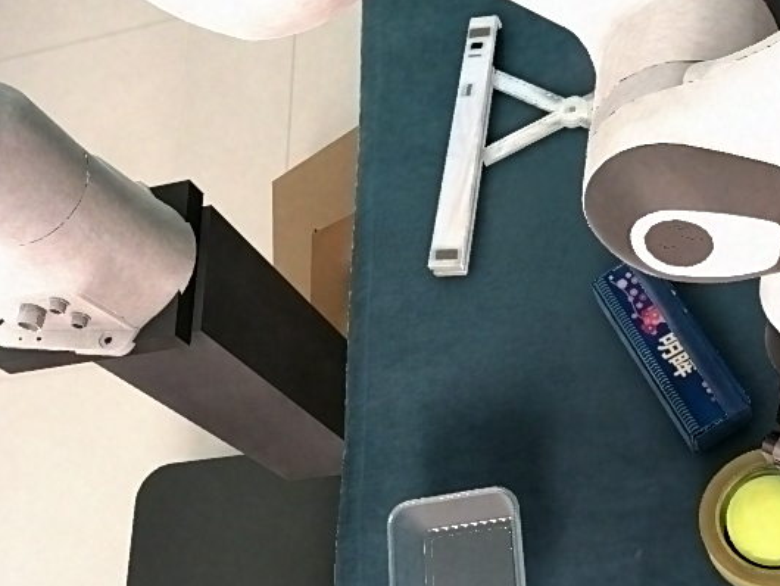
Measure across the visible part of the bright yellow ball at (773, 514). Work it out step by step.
Actual span ≈ 6.4 cm
Edges: (773, 475), (773, 565)
Span in the image = 565 - 475 = 90 px
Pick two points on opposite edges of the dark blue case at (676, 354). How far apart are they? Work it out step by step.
Actual span ≈ 16.8 cm
Edges: (618, 263), (727, 435)
Span in the image = √((727 - 618)² + (435 - 263)²) = 204 px
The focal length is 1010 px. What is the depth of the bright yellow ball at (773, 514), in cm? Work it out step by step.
Depth = focal length × actual span / span in the image = 1010 × 6.4 / 90 = 71.8 cm
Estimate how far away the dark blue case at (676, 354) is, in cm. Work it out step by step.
Depth = focal length × actual span / span in the image = 1010 × 16.8 / 204 = 83.2 cm
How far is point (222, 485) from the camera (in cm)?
157.3
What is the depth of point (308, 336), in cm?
120.1
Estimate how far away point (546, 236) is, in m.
0.898
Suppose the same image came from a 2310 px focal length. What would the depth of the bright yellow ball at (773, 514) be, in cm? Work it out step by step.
Depth = focal length × actual span / span in the image = 2310 × 6.4 / 90 = 164.3 cm
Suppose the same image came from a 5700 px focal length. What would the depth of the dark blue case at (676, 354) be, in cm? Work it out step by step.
Depth = focal length × actual span / span in the image = 5700 × 16.8 / 204 = 469.4 cm
